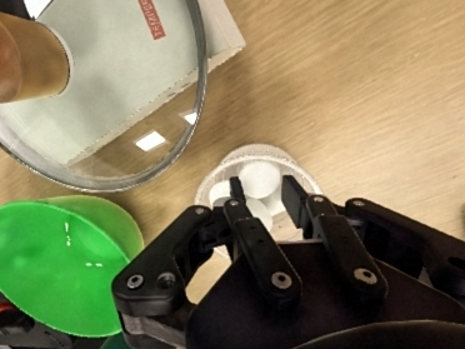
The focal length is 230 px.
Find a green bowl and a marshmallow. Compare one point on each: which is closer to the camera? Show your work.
Green bowl: pixel (73, 274), depth ≈ 27.3 cm
Marshmallow: pixel (265, 177), depth ≈ 15.2 cm
Compare the depths: 15.2 < 27.3
Closer: marshmallow
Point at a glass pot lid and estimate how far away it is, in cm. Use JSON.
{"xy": [59, 83], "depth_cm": 11.4}
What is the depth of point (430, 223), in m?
0.21
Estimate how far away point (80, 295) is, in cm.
26.4
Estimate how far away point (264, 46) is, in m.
0.18
